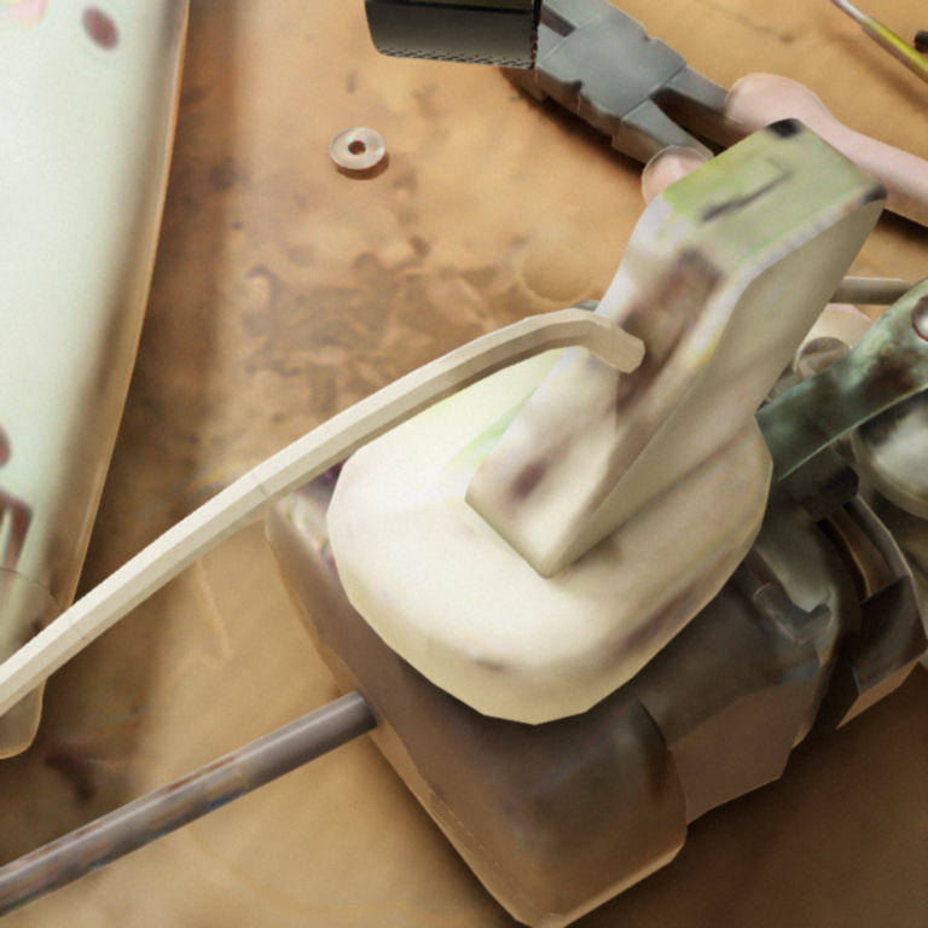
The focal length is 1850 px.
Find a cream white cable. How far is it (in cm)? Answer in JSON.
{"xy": [543, 340], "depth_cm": 25.3}
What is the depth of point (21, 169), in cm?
39.5
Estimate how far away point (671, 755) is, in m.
0.308
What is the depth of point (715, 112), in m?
0.445
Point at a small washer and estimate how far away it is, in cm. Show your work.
Pixel: (349, 137)
Edges: (328, 150), (386, 150)
Apparent size = 386 - 328 = 58 px
Real size: about 1.4 cm
Distance from the camera = focal length * real size / apparent size = 1850 * 1.4 / 58 = 44.7 cm
